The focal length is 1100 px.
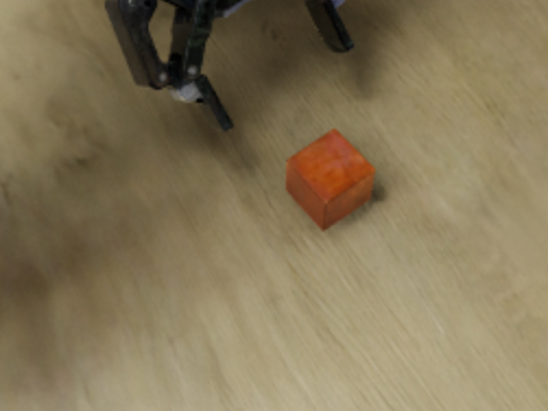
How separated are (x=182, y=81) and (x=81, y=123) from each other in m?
0.14

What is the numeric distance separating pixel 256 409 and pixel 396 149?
19.8 cm

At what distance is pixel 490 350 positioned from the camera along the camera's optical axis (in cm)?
68.4

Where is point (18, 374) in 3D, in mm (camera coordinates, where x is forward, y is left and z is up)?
(671, 157, -106)

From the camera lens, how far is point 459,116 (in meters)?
0.76

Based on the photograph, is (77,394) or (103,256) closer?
(77,394)

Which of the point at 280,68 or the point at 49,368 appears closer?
the point at 49,368

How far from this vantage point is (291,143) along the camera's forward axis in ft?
2.46

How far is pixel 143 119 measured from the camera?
2.485ft

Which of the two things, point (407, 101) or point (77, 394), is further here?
point (407, 101)

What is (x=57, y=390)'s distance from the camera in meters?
0.67

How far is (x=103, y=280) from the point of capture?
701 mm

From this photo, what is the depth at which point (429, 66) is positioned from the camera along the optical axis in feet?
2.55

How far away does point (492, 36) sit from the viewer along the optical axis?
0.79m

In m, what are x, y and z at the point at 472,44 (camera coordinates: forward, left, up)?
(0.785, -0.132, 0.110)

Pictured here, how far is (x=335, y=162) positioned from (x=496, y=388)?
15.8 cm

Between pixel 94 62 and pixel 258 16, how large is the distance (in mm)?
122

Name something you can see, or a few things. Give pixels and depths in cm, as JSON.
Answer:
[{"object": "orange cube", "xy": [317, 189], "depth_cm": 68.7}]
